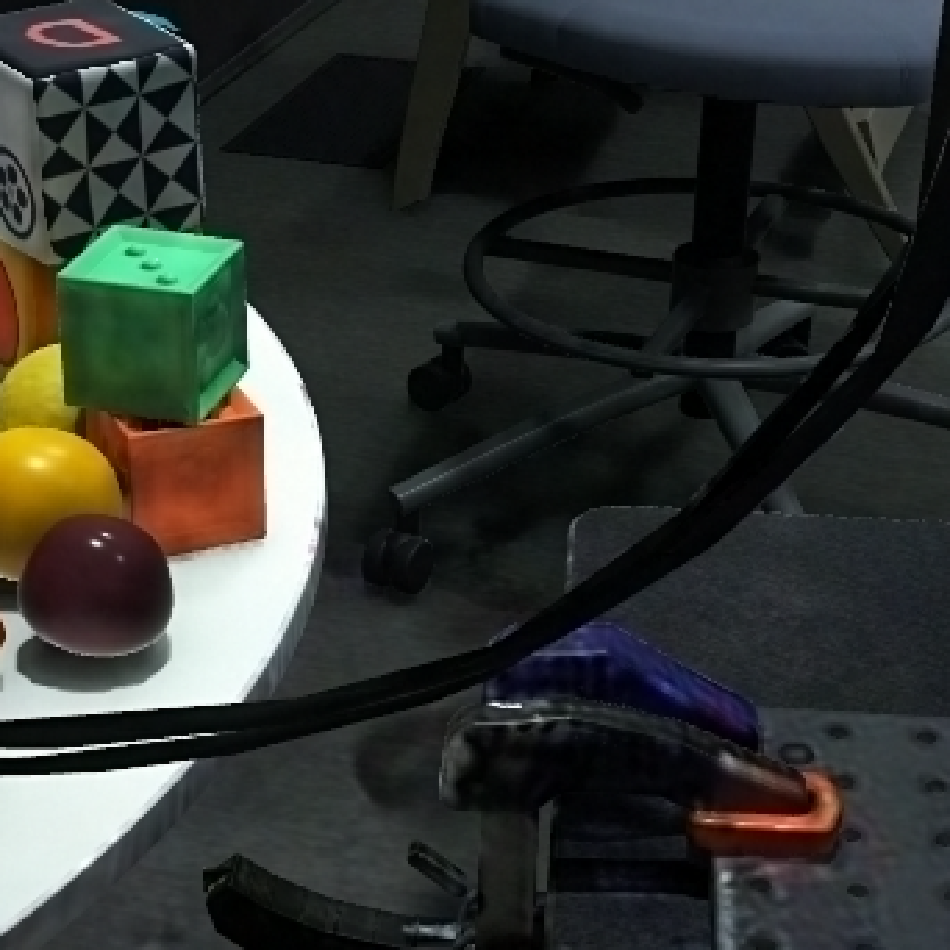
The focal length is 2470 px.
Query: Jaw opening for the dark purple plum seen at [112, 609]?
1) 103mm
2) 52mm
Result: 2
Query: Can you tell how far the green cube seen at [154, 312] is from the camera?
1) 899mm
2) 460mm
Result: 1
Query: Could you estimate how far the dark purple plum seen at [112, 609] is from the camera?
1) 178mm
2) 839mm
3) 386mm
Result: 2
